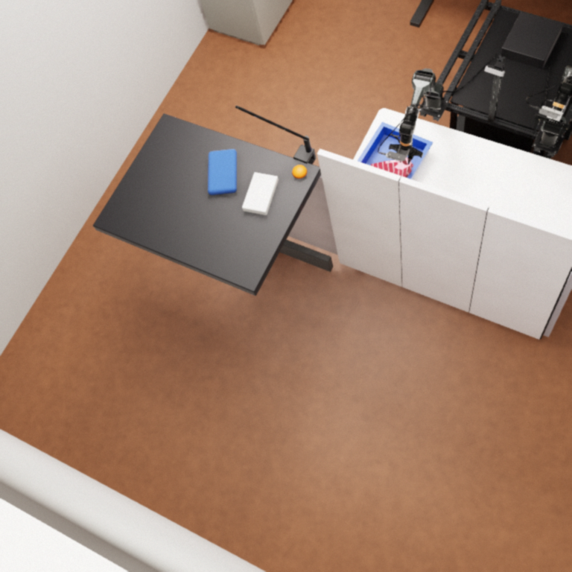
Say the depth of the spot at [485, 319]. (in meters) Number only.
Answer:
4.22
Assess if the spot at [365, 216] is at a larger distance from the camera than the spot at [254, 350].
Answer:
no
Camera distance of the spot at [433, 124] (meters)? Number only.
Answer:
3.95
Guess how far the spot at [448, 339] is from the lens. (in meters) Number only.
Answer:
4.26
